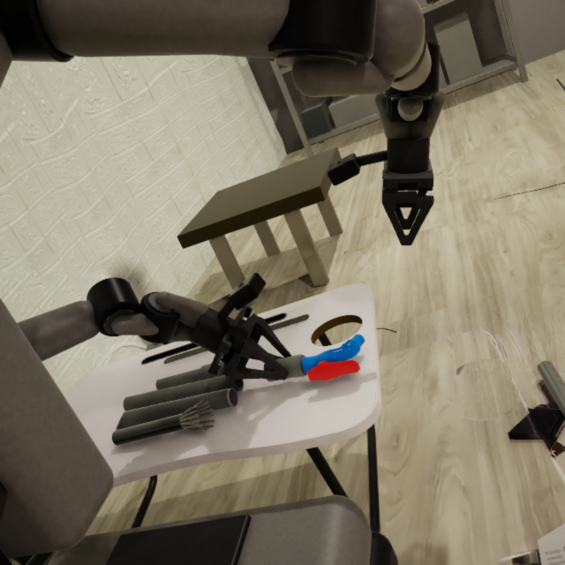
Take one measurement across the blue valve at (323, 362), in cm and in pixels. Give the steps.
Actual span ~ 10.2 cm
Edges: (288, 374), (358, 352)
Apparent span = sqrt((358 - 288)**2 + (374 - 352)**2) = 73 px
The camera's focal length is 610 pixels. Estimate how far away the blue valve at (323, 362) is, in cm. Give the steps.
Depth = focal length * actual span / apparent span = 610 * 10.2 / 73 = 85.2 cm
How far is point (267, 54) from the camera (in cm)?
45.6
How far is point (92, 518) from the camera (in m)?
0.540
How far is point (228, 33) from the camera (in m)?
0.434
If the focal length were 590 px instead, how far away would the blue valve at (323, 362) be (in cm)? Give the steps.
Depth = focal length * actual span / apparent span = 590 * 10.2 / 73 = 82.4 cm
